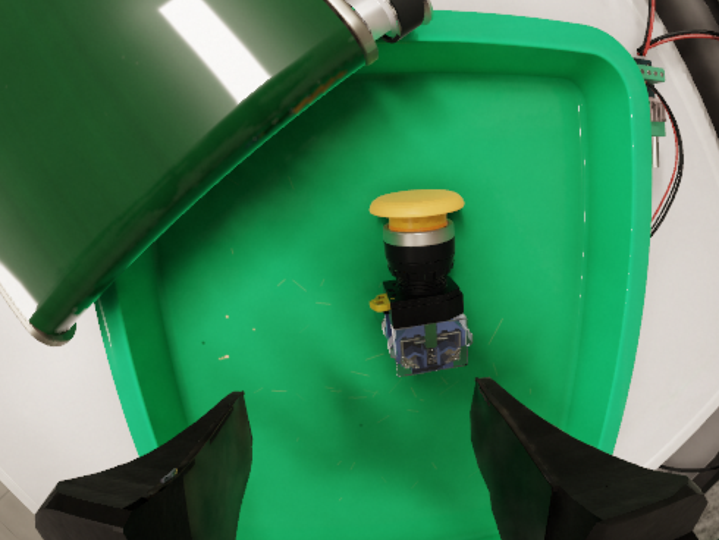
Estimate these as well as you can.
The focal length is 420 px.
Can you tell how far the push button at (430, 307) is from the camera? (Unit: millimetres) 164mm
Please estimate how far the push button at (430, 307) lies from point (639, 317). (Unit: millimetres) 108mm
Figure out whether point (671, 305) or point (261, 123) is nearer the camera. Point (261, 123)
